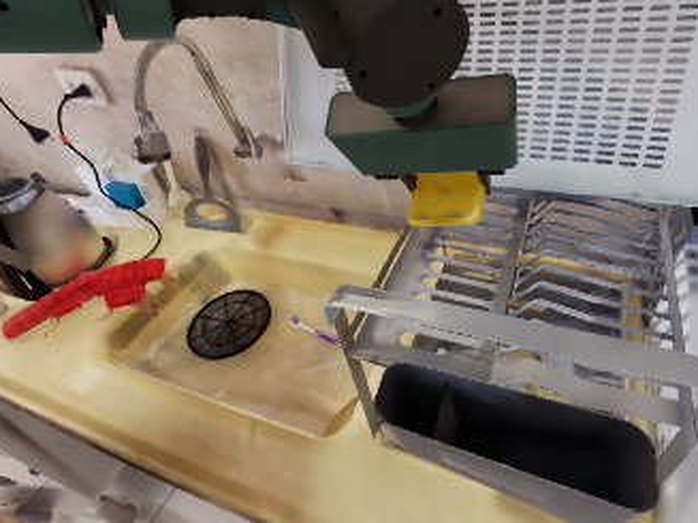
- Tell me the distance from the viewpoint to the red cloth at [112, 280]. Give it in mm.
- 915 mm
- Not the pixel distance, the real one: how far is the red cloth at [112, 280] from the steel dish rack at [575, 344] (mm)?
- 885 mm
- From the camera's point of view, is the point at [270, 340] more than 400 mm away?
- yes
- I'd like the distance from the camera to the cutlery basket at [588, 447]. Give it in mm.
- 350 mm
